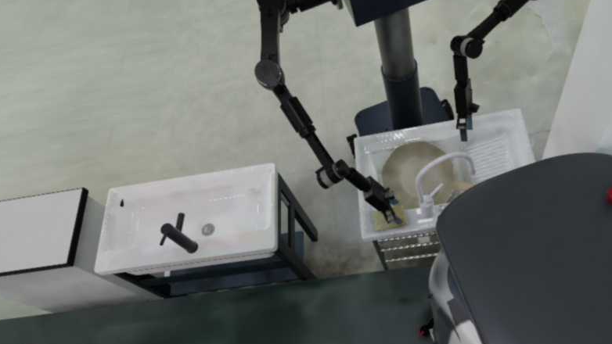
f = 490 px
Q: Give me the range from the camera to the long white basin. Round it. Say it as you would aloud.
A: one hundred eighty-nine centimetres
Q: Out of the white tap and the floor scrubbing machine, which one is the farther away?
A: the white tap
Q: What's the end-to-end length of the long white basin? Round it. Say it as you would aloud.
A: ninety-four centimetres
